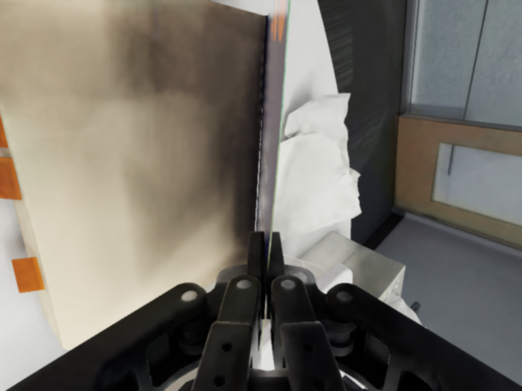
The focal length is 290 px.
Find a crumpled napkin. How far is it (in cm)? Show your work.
Location: (327, 121)
Endpoints: (284, 128), (347, 129)
Span in the image = sqrt((347 - 284)^2 + (129 - 128)^2) = 63 px
Real span ≈ 7.3 cm
Distance from the camera = focal length * real span / span in the image = 290 * 7.3 / 63 = 33.6 cm
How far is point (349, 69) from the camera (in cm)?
160.2
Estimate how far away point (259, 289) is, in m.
0.102
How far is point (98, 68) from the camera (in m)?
0.172
